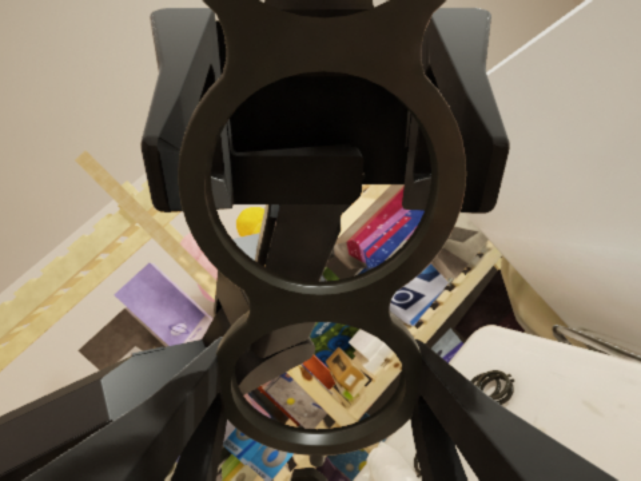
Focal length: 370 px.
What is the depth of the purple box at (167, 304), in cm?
96.2
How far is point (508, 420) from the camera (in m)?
0.07
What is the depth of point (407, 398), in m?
0.10
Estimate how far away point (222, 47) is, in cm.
14.6
